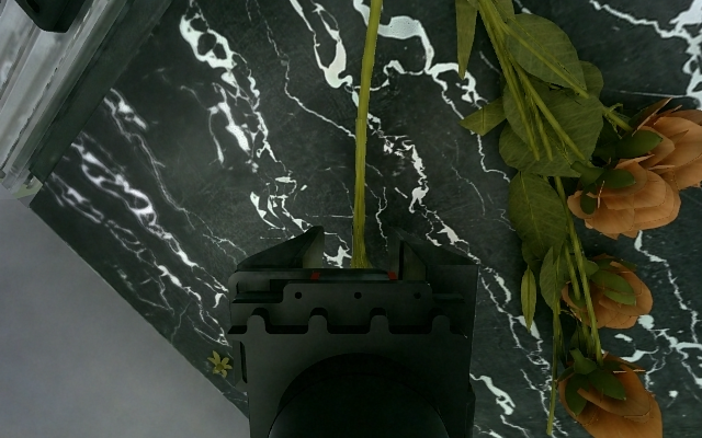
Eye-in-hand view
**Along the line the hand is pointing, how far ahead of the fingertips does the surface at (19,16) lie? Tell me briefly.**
71 millimeters more.

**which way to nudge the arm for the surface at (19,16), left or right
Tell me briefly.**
From what I can see, left.

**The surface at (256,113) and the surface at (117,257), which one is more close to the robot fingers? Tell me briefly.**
Looks like the surface at (256,113).

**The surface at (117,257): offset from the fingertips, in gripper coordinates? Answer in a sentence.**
You'd move 242 millimeters left, 42 millimeters down and 114 millimeters forward.

